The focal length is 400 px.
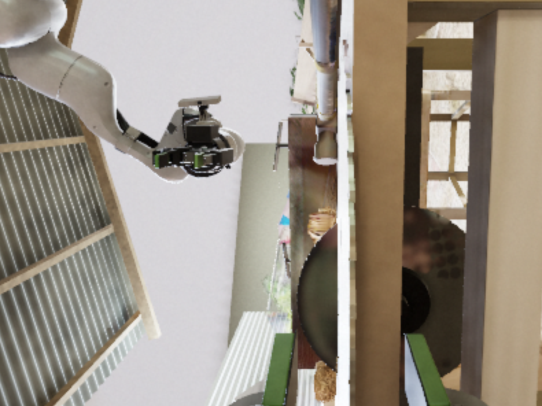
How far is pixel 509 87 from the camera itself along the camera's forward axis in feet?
0.74

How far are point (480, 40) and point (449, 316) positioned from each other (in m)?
0.43

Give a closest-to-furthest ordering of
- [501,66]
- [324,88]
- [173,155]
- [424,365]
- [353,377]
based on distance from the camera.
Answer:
[424,365]
[353,377]
[501,66]
[324,88]
[173,155]

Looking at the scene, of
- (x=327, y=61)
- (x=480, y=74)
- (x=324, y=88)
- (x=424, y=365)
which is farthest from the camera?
(x=324, y=88)

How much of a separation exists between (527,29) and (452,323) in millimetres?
454

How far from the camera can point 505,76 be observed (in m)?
0.22

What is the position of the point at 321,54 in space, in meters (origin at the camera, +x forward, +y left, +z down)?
(0.332, -0.047, -0.134)

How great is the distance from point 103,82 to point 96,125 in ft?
0.30

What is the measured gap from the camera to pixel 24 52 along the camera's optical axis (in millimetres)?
810

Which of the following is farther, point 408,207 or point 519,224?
point 408,207

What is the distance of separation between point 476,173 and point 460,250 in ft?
0.99

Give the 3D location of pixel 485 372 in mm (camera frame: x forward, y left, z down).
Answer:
(281, -152, 116)

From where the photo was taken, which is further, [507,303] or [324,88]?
[324,88]

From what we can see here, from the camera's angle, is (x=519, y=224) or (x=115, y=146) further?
(x=115, y=146)

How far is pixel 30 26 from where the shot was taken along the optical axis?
76.7 centimetres

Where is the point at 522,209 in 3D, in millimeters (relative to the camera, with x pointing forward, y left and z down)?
(246, -169, 4)

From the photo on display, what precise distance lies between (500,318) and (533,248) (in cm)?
5.4

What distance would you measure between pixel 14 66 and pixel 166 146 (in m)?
0.32

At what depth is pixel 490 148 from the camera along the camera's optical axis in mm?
240

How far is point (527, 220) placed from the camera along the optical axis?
0.25 m

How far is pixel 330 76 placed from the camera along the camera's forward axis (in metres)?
0.36

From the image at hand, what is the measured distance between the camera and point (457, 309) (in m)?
0.56

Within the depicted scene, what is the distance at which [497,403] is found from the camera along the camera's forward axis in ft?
0.94
